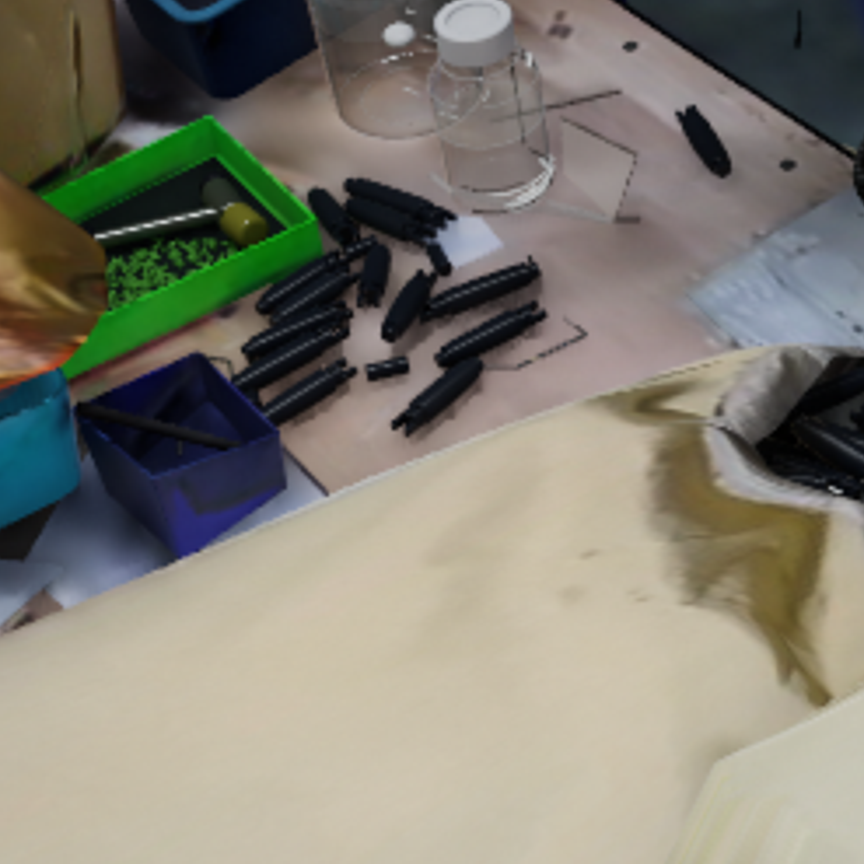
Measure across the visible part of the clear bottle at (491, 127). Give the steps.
Actual size ≈ 7.0 cm
Edge pixels: (437, 137), (545, 119)
Size in pixels = √((545 - 437)² + (137 - 119)²) = 109 px
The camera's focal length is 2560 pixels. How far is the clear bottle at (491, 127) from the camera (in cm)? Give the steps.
Depth = focal length · actual size / size in pixels = 2560 · 7.0 / 109 = 164.4 cm
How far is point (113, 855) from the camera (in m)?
1.247
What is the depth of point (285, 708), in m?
1.278
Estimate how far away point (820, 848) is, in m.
0.959
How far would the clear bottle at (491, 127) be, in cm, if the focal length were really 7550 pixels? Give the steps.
Depth = focal length · actual size / size in pixels = 7550 · 7.0 / 109 = 484.9 cm
